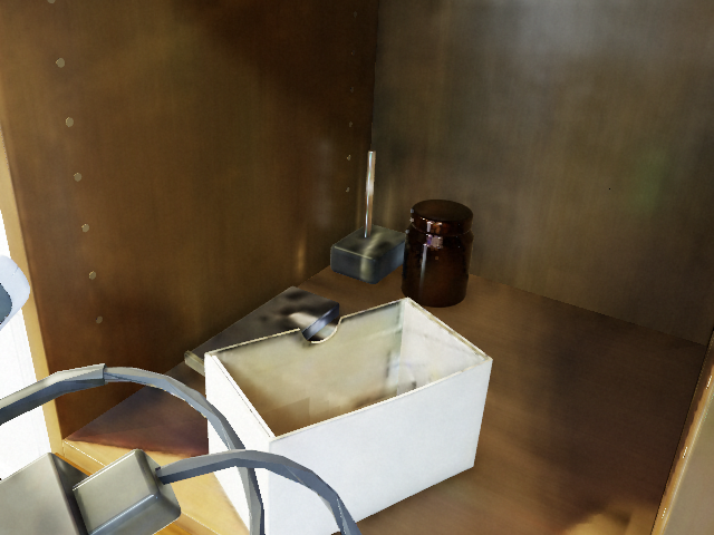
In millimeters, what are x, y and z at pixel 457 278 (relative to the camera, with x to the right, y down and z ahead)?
(88, 9, 596)

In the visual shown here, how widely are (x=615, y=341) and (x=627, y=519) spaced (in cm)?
20.0

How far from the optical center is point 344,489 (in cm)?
36.9

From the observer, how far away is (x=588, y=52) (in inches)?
21.13

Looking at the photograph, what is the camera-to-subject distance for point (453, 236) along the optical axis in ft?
1.90

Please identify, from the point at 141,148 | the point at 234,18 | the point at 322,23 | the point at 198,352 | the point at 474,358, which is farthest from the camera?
the point at 322,23

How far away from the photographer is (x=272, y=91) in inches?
20.60

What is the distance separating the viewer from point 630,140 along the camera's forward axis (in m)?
0.54

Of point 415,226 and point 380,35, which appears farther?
point 380,35

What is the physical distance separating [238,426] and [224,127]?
22.7cm

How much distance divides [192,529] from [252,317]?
7.68 inches

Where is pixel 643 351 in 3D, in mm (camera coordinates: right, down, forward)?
(233, 69, 560)

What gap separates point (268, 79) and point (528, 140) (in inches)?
8.97

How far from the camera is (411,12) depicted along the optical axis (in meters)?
0.60

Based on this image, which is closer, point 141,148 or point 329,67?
point 141,148

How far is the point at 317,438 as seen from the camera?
13.36 inches

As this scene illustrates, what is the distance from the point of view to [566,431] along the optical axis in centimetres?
46.8
